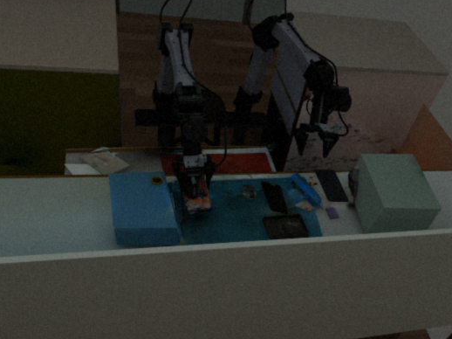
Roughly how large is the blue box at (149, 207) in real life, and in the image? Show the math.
Actual size ≈ 16.6 cm
Edges: (111, 211), (174, 206)
Apparent size = √((174 − 111)² + (211 − 206)²) = 63 px
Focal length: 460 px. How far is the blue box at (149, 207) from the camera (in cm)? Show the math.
Depth = focal length × actual size / apparent size = 460 × 16.6 / 63 = 121.2 cm
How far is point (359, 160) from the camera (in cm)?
150.3
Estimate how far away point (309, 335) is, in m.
1.427
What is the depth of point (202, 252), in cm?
97.9
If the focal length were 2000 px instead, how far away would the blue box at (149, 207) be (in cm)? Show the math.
Depth = focal length × actual size / apparent size = 2000 × 16.6 / 63 = 527.0 cm
